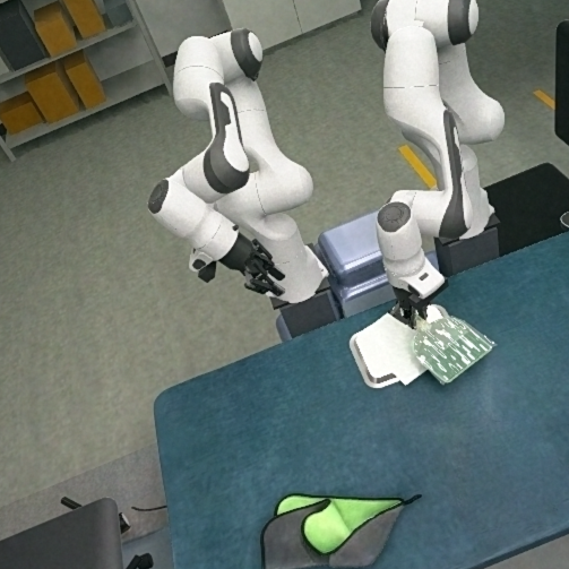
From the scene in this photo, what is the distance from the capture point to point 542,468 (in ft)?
4.30

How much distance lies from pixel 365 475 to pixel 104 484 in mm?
1456

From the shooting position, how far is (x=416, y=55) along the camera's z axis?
127.5 centimetres

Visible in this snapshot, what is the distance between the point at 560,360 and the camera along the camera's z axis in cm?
147.0

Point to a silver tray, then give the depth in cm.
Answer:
(367,361), 160.2 cm

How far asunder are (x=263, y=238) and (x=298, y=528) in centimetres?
71.4

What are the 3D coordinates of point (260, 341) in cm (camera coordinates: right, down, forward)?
(-10.1, 24.2, 281.0)

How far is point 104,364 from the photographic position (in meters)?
2.98

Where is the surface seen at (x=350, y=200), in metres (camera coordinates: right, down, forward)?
(0.327, -0.416, 3.295)

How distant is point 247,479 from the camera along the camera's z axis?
1.49 m

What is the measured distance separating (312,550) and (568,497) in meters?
0.51

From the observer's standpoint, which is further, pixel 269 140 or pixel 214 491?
pixel 269 140

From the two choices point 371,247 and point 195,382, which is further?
point 371,247

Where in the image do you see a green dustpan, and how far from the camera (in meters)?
(446,348), 1.488 meters

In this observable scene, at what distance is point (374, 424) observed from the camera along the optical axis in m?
1.49

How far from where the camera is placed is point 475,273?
5.645ft

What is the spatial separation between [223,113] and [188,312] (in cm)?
181.9

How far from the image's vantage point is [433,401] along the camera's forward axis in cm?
149.0
